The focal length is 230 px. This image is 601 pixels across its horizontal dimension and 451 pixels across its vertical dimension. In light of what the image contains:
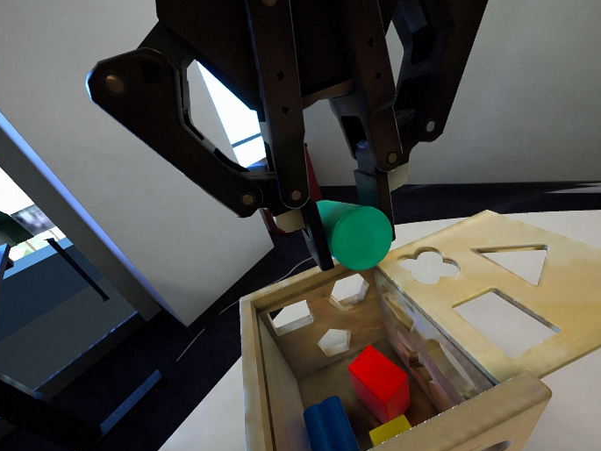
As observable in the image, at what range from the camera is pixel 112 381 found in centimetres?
126.0

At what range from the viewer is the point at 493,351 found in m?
0.124

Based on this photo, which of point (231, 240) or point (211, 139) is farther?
point (231, 240)

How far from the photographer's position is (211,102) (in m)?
1.324

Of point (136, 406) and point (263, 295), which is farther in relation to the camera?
point (136, 406)

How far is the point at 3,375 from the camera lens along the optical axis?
29.33 inches

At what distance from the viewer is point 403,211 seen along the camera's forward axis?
190.6 cm

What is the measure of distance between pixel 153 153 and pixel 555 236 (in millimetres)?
1366

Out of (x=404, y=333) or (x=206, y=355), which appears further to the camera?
(x=206, y=355)

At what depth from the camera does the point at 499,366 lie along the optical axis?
0.117m

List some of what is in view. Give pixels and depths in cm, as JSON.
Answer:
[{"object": "red block", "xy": [368, 376], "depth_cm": 19.3}, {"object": "green block", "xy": [364, 241], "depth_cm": 10.3}]

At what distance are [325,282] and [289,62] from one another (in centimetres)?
18.1

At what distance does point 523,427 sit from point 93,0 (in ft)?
5.194

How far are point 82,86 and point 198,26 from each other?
1.291m

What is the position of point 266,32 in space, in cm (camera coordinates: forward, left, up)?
(6.4, 0.9, 5.3)

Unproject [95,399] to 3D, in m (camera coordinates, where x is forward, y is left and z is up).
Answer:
(1.190, 1.106, -0.943)

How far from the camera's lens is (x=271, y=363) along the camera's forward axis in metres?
0.180

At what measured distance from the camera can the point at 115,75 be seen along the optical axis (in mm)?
62
